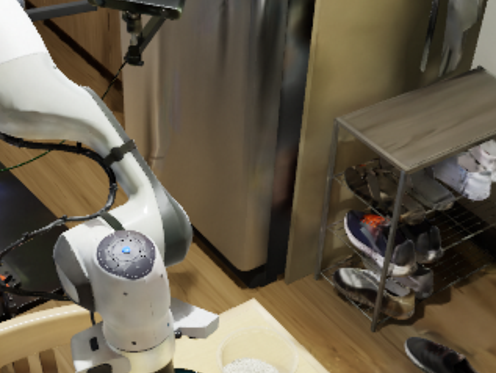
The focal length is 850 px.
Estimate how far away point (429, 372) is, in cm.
256.1
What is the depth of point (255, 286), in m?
2.77
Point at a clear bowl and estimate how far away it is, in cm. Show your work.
Pixel: (265, 347)
Edge pixels: (217, 367), (298, 367)
Apparent size = 298 − 217 = 81 px
Physical size ≈ 13.3 cm
Depth = focal length × physical size ÷ apparent size = 850 × 13.3 ÷ 81 = 139.6 cm
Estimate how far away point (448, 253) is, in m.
3.04
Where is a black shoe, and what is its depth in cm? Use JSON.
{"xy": [434, 362], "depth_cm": 253.6}
